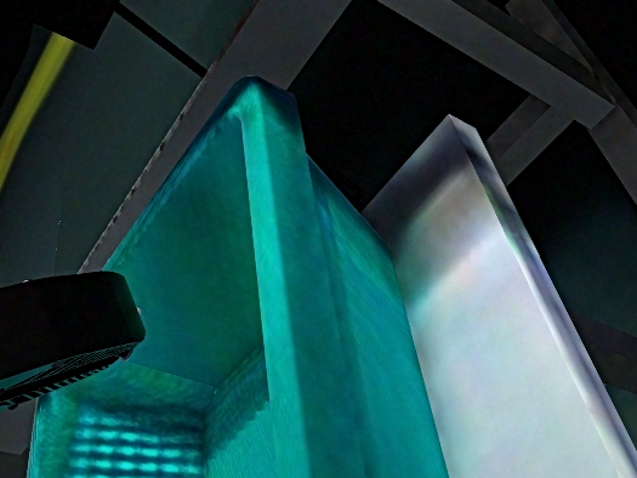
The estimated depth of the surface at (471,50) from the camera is 30.0 inches.
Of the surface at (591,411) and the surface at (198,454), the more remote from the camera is the surface at (198,454).
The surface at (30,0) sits 24.4 inches from the camera.
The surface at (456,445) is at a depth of 12.9 inches.
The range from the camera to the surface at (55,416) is 19.2 inches.
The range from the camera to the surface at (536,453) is 11.5 inches.
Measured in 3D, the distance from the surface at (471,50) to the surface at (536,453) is 21.5 inches.
